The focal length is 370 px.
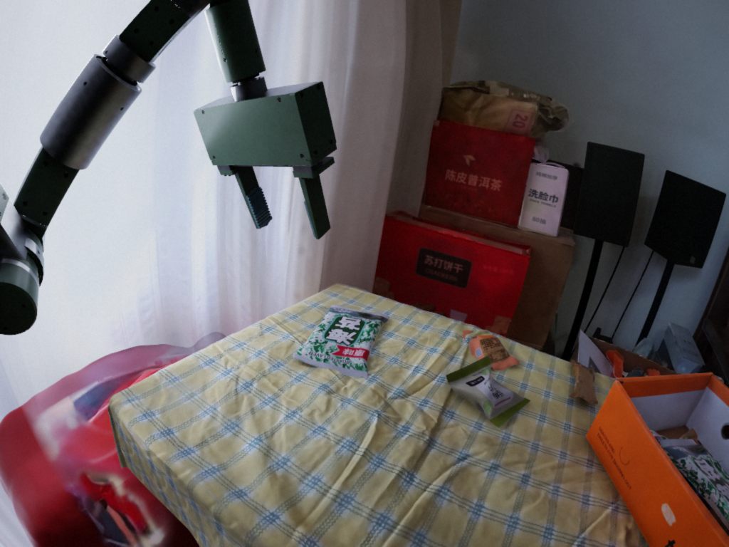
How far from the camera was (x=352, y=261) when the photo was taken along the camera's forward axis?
2.347 feet

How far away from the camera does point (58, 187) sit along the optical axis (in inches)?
10.19

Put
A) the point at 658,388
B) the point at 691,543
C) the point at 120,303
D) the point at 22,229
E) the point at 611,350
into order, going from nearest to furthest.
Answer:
the point at 691,543 < the point at 22,229 < the point at 658,388 < the point at 120,303 < the point at 611,350

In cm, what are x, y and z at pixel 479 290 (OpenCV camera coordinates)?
(23.8, 3.6, 75.1)

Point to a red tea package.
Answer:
[456, 184]

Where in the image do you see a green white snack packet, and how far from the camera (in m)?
(497, 408), 0.337 m

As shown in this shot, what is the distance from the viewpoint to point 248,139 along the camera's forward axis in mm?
346

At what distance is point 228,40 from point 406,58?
1.704 ft

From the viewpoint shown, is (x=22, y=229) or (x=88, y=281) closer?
(x=22, y=229)

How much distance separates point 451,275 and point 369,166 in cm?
28.6

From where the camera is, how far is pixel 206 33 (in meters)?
0.433

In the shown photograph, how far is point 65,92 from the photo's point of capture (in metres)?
0.334

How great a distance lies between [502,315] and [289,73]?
0.607 m

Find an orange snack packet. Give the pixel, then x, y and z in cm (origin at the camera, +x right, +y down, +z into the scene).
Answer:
(485, 342), at (15.3, 8.7, 45.4)

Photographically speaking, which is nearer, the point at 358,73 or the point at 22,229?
the point at 22,229

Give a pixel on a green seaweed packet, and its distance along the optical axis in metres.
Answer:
(342,348), 0.408 metres

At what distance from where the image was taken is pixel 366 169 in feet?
2.146

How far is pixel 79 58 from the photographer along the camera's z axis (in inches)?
12.96

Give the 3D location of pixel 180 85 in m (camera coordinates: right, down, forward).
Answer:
(-0.262, -0.267, 0.443)

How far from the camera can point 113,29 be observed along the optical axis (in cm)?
34.6

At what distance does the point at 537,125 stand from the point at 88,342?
1.056 m
